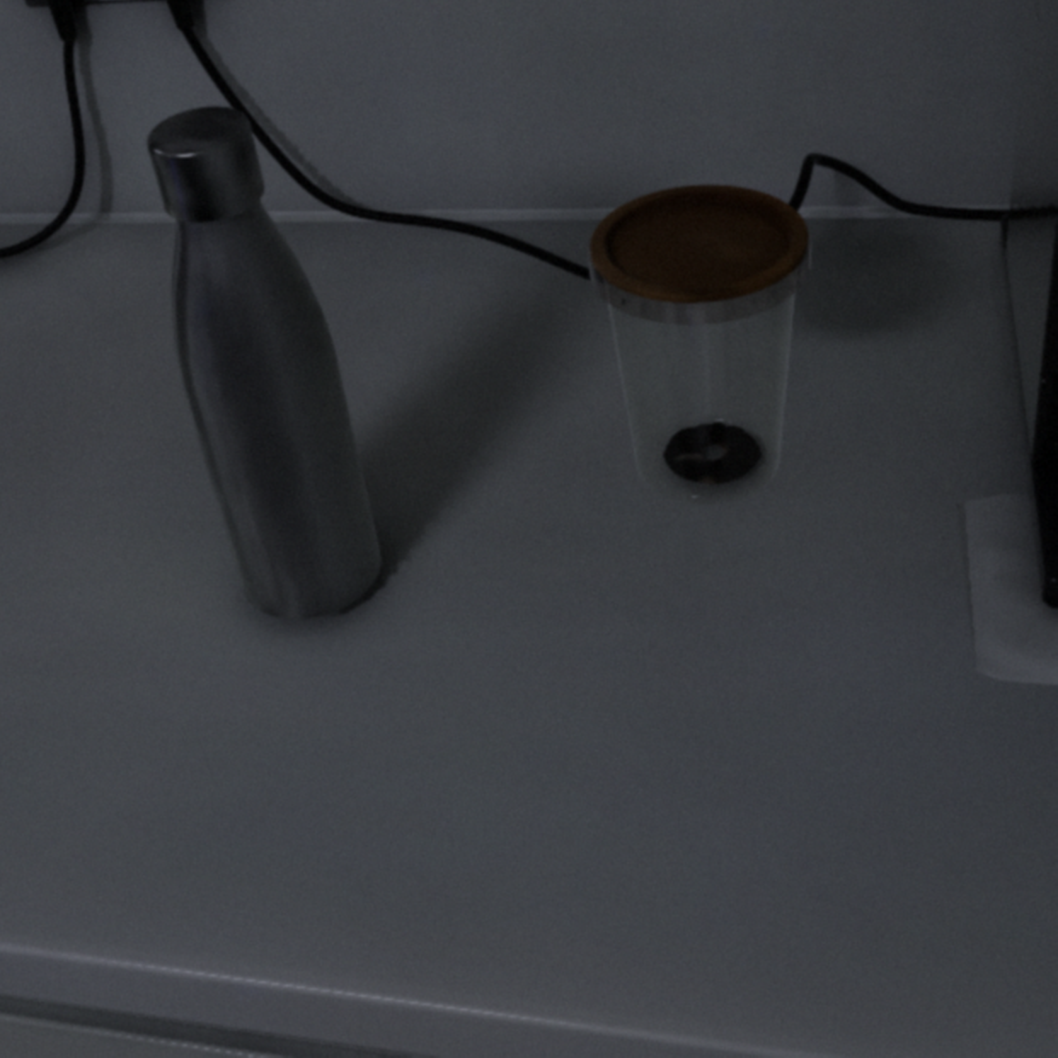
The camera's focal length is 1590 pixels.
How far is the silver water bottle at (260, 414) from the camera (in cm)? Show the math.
Actual size ≈ 6.9 cm
Edges: (195, 431), (345, 394)
Size in the image = √((345 − 195)² + (431 − 394)²) = 154 px
Distance from the camera = focal length × actual size ÷ size in the image = 1590 × 6.9 ÷ 154 = 71.2 cm
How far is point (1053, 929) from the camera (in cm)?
57.9
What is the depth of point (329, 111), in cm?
104.0
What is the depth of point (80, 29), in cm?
104.7
